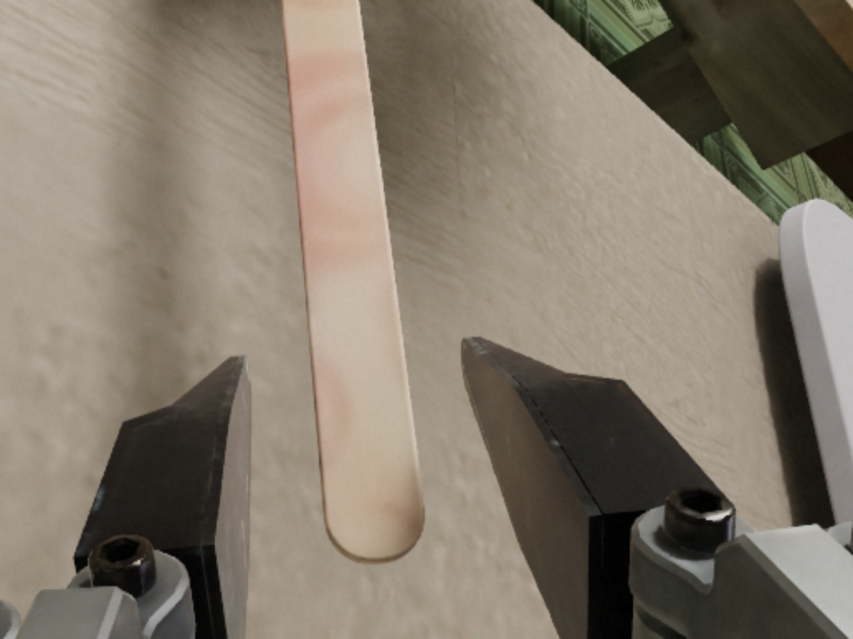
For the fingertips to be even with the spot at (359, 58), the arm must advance 34 mm.
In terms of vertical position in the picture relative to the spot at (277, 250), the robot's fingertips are further down.
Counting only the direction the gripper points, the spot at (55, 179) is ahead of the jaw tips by 40 mm.
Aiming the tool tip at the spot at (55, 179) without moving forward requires 54 mm to the left and 21 mm up.
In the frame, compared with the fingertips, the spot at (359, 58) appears higher.
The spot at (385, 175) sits 109 mm from the gripper's fingertips.
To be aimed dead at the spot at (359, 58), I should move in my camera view up.
